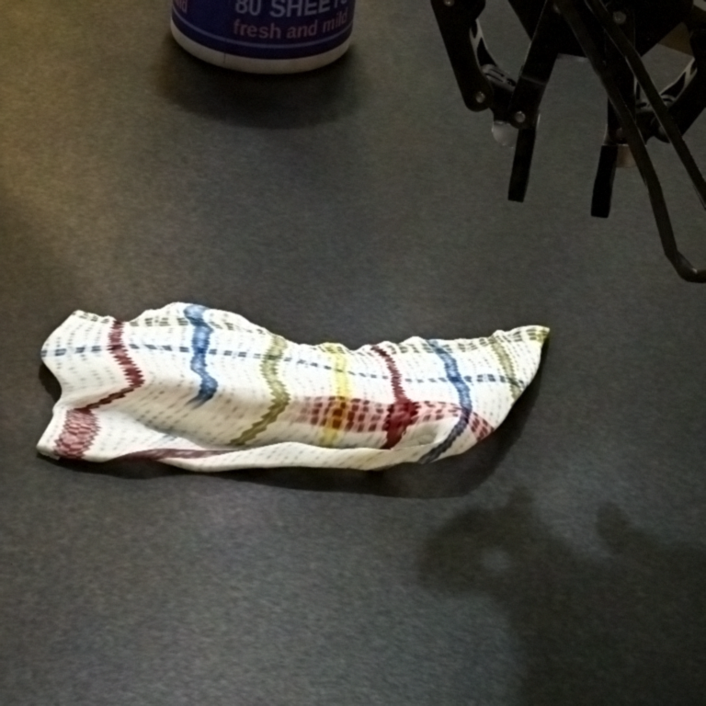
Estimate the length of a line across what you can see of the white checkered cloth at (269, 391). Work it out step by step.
Actual span ≈ 21.1 cm
Edges: (56, 378), (511, 407)
Apparent span = √((511 − 56)² + (407 − 378)²) = 456 px
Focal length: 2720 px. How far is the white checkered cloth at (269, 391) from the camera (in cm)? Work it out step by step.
Depth = focal length × actual span ÷ apparent span = 2720 × 21.1 ÷ 456 = 125.9 cm
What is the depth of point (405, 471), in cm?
123.9
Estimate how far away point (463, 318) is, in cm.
135.8
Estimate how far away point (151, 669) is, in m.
1.10
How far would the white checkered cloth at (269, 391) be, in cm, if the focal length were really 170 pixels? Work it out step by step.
Depth = focal length × actual span ÷ apparent span = 170 × 21.1 ÷ 456 = 7.9 cm
